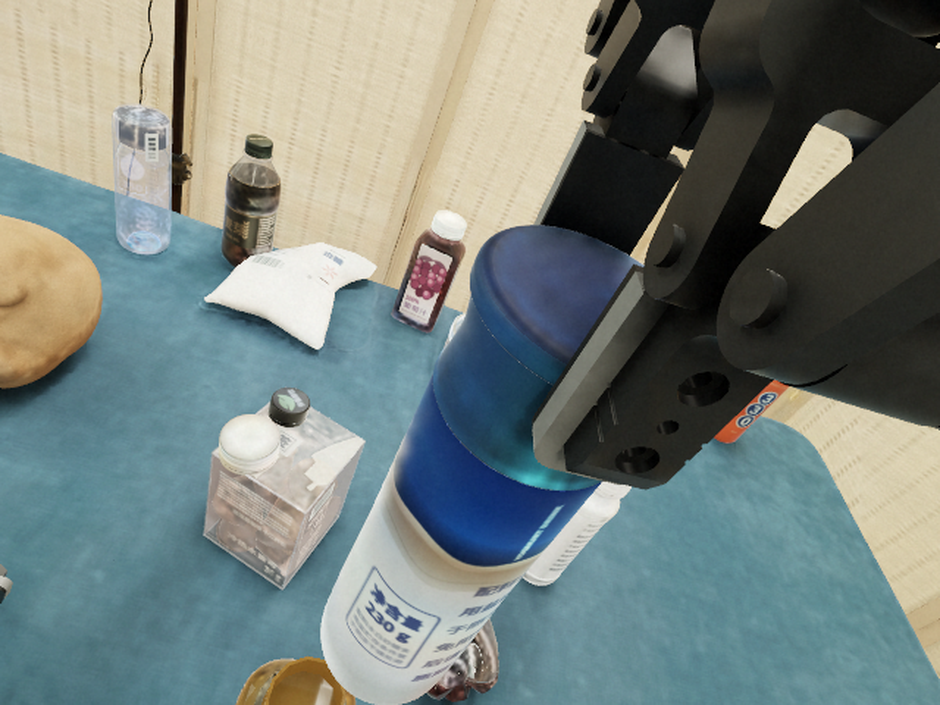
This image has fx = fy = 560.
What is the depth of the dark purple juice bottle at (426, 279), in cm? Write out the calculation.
Actual size ~ 6.1 cm
Edge pixels: (405, 271), (450, 289)
Size in pixels = sqrt((450 - 405)**2 + (289 - 271)**2) = 48 px
Depth = focal length * actual size / size in pixels = 560 * 6.1 / 48 = 71.2 cm
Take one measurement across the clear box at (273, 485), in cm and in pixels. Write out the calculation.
Actual size ~ 13.7 cm
Edge pixels: (228, 551), (323, 414)
Size in pixels = sqrt((323 - 228)**2 + (551 - 414)**2) = 167 px
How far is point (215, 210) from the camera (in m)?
1.372
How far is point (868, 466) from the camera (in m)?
1.232
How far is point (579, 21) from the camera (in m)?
1.033
